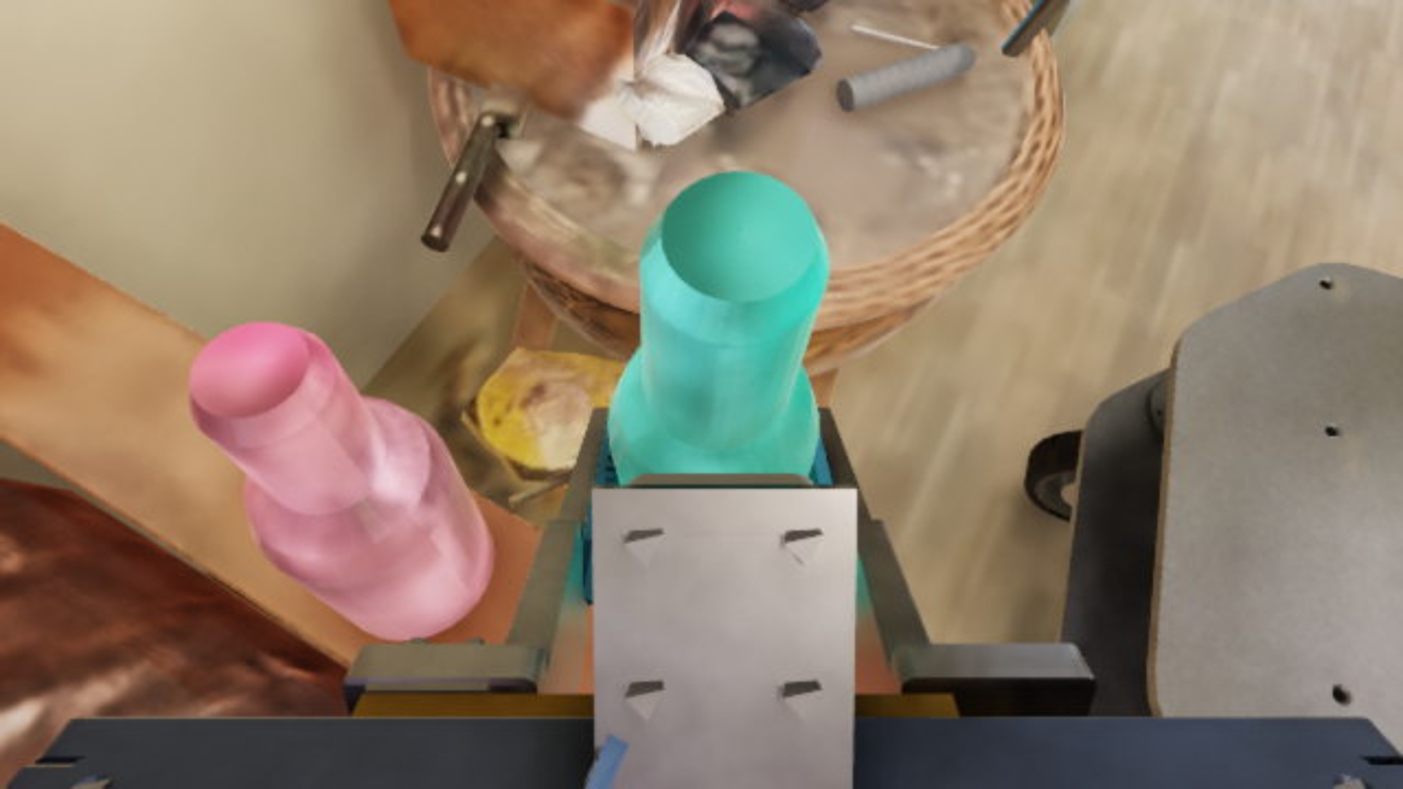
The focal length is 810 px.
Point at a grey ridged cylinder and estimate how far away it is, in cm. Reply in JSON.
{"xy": [880, 90], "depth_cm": 62.4}
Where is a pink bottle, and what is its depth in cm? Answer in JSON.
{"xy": [318, 522], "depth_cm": 19.5}
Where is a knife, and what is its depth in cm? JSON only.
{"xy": [505, 106], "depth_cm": 59.4}
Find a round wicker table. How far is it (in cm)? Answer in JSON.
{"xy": [908, 275], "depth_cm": 57.1}
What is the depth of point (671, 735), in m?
0.09
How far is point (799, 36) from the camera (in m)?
0.63
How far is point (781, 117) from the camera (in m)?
0.63
